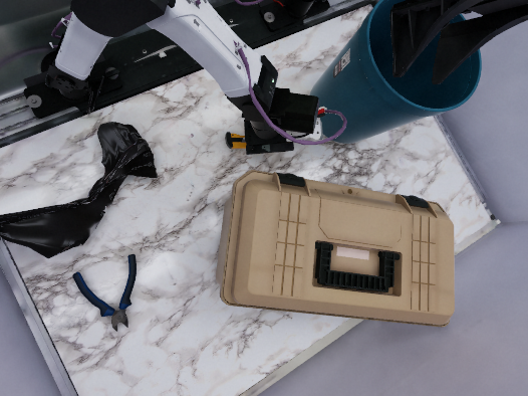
Is the tan toolbox more than 10 cm in width? (yes/no)
Answer:
Yes.
Could you tell me how long the tan toolbox is in the real world in centimeters? Digits only.
Answer:
43.6
Which one's further back, the tan toolbox or the blue handled pliers?
Answer:
blue handled pliers
